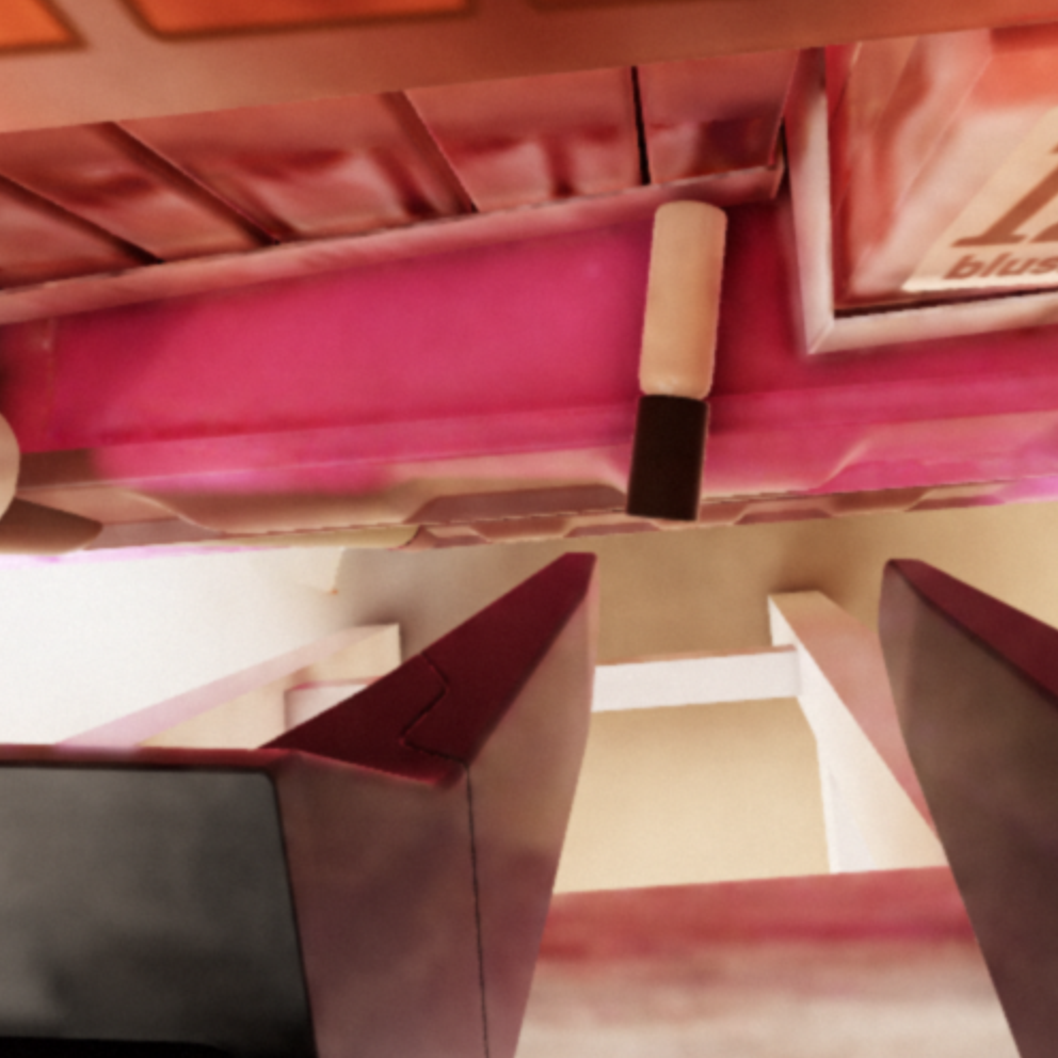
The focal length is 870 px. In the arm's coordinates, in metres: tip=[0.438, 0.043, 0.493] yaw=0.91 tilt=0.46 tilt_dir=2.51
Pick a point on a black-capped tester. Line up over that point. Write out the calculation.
Black-capped tester: at (692, 242)
Spot straight below the gripper: (686, 557)
Error right in the image ≈ -0.005 m
Error up in the image ≈ 0.066 m
Image right, in the arm's axes = (cos(yaw), sin(yaw)) = (cos(0.91), sin(0.91)) = (0.614, 0.790)
Image up, in the arm's axes = (-sin(yaw), cos(yaw)) = (-0.790, 0.614)
Move = error right · image right + error up · image up = -0.005 · (0.614, 0.790) + 0.066 · (-0.790, 0.614) = (-0.055, 0.037) m
Goal = tip + move = (0.438, 0.043) + (-0.055, 0.037) = (0.383, 0.080) m
Length of the move = √((-0.055)² + 0.037²) = 0.066 m
Lined up before moving (within 0.02 m)? 0.066 ≥ 0.02, so no
